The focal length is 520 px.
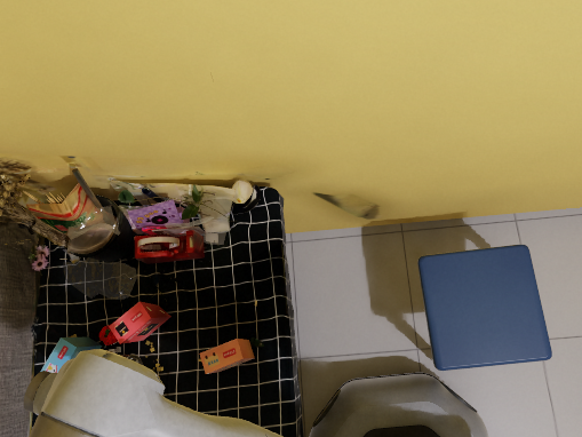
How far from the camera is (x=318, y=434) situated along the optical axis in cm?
156.5

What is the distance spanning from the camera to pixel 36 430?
467 millimetres

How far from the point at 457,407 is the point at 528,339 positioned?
0.312 meters

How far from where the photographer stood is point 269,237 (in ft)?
3.891

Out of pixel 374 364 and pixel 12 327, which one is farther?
pixel 374 364

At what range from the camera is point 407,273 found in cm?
185.4

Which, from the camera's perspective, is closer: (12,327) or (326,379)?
(12,327)

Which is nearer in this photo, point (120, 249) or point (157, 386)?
point (157, 386)

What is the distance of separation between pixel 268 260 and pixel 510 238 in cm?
105.3

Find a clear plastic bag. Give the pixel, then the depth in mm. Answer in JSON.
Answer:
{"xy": [104, 284], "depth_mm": 1190}

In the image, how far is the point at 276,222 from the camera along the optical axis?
1.191 m

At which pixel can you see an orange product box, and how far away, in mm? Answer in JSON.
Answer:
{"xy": [217, 354], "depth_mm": 1041}

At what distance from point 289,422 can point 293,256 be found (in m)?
0.863

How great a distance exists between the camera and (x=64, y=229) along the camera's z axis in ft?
3.463

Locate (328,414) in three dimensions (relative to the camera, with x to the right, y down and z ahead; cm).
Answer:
(11.3, 57.7, 159.2)

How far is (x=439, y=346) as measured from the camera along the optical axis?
137.6cm

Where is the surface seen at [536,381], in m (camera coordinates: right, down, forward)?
(0.806, 0.532, 1.731)

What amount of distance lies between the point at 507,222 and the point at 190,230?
3.976ft

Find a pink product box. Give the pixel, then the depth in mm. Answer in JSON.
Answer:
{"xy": [145, 314], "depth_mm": 1078}

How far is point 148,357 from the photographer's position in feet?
3.834
